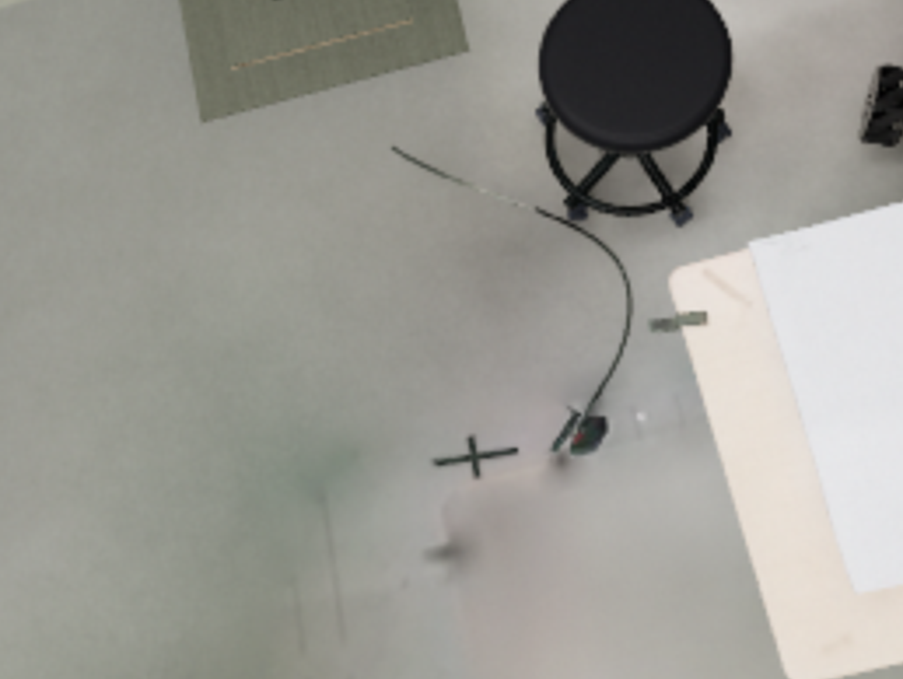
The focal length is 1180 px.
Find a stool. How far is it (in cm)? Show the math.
Position in the image: (670, 64)
Opposite edges: (546, 99), (723, 99)
Size in the image = 723 - 546 = 177 px
Physical size ≈ 28.8 cm
Distance = focal length × physical size / size in the image = 1180 × 28.8 / 177 = 192.0 cm
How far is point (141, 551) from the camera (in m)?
2.396
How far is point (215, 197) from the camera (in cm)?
252.8
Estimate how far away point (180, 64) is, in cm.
260.5
